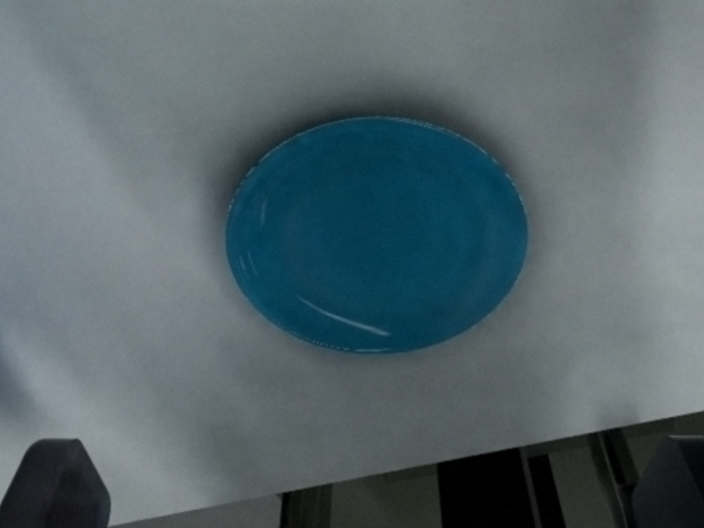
depth at pixel (120,71) = 174mm.
depth at pixel (28,507) = 80mm.
depth at the blue plate at (321,232) = 206mm.
depth at pixel (691,387) = 263mm.
depth at pixel (9,446) = 298mm.
